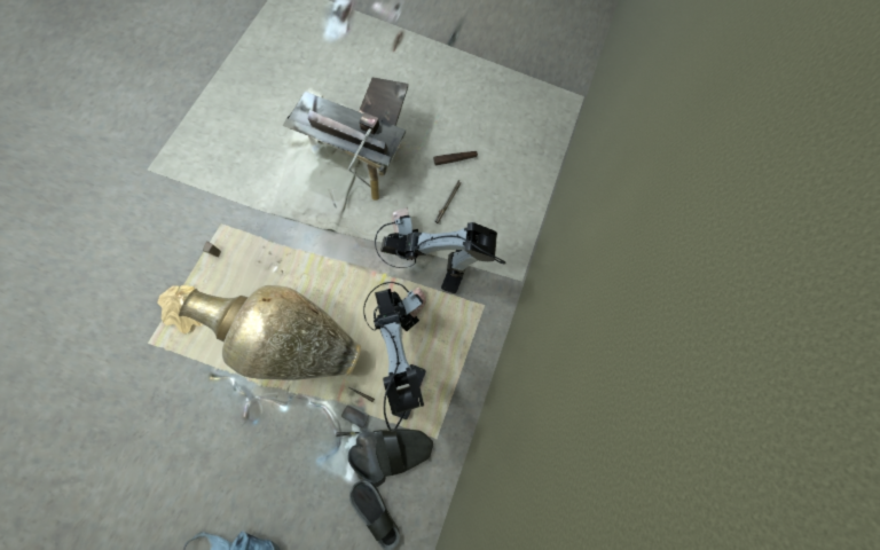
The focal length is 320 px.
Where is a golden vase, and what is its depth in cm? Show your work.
Location: (304, 338)
Endpoints: (269, 285), (269, 379)
Apparent size = 379 - 285 = 94 px
Real size ~ 30.5 cm
Depth = focal length * real size / apparent size = 320 * 30.5 / 94 = 103.8 cm
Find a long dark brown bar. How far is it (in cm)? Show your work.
Location: (352, 134)
Endpoints: (308, 117), (363, 140)
Apparent size = sqrt((363 - 308)**2 + (140 - 117)**2) = 60 px
Real size ~ 21.5 cm
Depth = focal length * real size / apparent size = 320 * 21.5 / 60 = 114.7 cm
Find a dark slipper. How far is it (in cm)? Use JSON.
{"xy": [382, 532], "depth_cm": 111.6}
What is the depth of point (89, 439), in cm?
115.6
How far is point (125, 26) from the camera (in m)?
1.542
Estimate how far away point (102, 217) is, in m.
1.334
